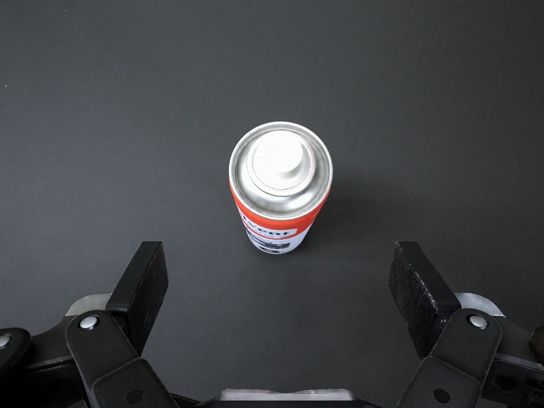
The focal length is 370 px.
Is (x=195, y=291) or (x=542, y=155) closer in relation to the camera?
(x=195, y=291)

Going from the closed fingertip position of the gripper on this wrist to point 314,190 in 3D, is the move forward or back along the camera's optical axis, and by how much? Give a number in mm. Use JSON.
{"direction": "forward", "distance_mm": 23}

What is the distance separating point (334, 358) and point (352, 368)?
0.050 ft

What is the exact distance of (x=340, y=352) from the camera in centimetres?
29.3

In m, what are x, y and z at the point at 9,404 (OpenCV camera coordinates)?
(-0.064, 0.049, 0.091)

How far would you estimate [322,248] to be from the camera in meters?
0.313

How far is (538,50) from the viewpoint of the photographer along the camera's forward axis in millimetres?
360

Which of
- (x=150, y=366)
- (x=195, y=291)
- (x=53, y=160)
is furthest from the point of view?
(x=53, y=160)

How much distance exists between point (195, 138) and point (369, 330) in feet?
0.725

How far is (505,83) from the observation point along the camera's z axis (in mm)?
351

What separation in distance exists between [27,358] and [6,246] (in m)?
0.277

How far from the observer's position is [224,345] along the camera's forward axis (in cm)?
29.4

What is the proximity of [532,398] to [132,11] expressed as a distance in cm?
41.8

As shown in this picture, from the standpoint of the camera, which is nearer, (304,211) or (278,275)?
(304,211)

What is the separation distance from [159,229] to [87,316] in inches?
8.83

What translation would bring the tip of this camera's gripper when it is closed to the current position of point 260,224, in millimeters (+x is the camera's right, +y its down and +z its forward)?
(-9, -6, 39)

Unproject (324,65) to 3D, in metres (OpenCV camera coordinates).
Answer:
(0.050, -0.132, 0.355)

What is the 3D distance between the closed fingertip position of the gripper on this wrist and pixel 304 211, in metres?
0.032

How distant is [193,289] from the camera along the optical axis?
305 mm

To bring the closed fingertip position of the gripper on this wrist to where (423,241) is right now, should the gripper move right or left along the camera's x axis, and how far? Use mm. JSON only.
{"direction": "right", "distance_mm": 125}

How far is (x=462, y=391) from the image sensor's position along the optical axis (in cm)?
7.3

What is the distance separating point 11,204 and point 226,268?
19.4 centimetres

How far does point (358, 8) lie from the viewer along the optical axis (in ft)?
1.215

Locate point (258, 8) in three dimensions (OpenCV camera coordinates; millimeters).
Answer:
(-13, -194, 370)

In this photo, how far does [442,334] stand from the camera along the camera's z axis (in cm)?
9.2

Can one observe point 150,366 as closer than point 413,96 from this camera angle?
Yes

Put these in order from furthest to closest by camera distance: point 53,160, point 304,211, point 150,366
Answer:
point 53,160
point 304,211
point 150,366
